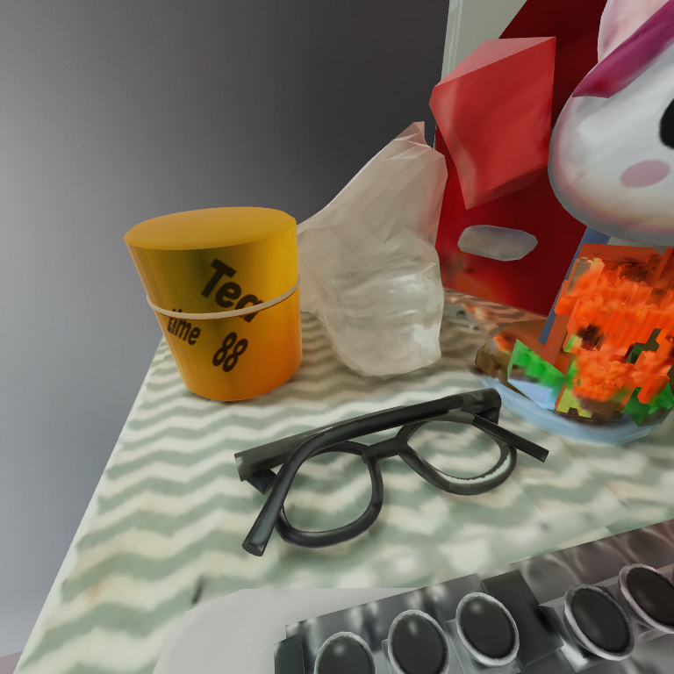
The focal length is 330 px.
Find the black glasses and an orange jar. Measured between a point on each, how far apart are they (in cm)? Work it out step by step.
Black glasses: at (484, 408), depth ≈ 18.2 cm
Orange jar: at (259, 347), depth ≈ 20.3 cm
Offset across the image ≈ 13.4 cm
Depth offset = 20.3 - 18.2 = 2.1 cm
Total distance = √(offset across the image² + depth offset²) = √(13.4² + 2.1²) = 13.6 cm
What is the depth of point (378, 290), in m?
0.24
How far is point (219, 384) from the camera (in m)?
0.21
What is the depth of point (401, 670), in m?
0.08
